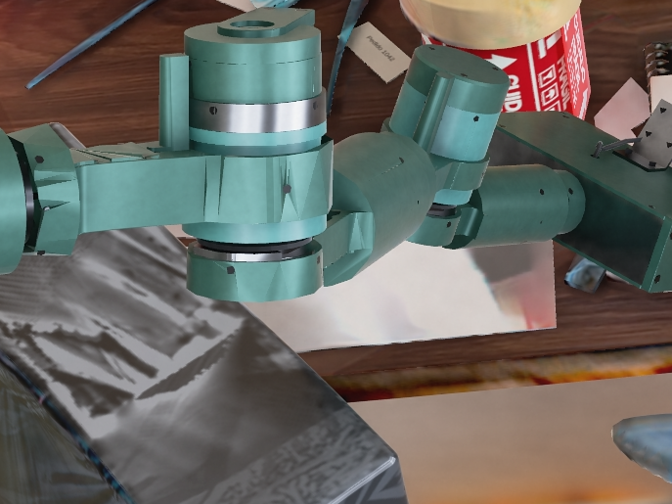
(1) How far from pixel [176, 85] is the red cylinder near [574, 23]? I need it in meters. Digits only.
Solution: 0.66
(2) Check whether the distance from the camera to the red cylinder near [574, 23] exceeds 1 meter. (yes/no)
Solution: yes
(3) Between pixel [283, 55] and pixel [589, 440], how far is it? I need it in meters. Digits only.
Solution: 1.52
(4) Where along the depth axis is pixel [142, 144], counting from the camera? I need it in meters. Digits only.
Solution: 1.69
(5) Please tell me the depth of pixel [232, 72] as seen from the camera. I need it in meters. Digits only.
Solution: 1.66
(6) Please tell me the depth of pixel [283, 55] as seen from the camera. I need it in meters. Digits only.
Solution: 1.66
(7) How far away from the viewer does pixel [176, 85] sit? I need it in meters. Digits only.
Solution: 1.67
